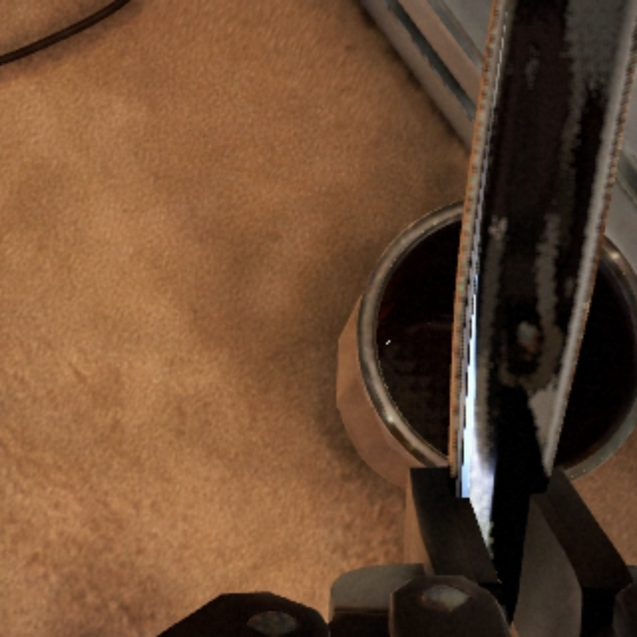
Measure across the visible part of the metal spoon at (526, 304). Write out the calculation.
True size ≈ 1.7 cm
Edges: (456, 290), (586, 316)
Size in pixels = √((586 - 456)² + (316 - 290)²) = 133 px
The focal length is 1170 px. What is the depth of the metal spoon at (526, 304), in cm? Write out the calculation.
Distance from the camera = focal length · true size / size in pixels = 1170 · 1.7 / 133 = 15.0 cm
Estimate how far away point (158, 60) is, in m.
0.392
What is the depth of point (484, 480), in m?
0.151
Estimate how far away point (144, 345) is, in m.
0.370
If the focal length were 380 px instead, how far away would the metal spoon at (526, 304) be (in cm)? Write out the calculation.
Distance from the camera = focal length · true size / size in pixels = 380 · 1.7 / 133 = 4.9 cm
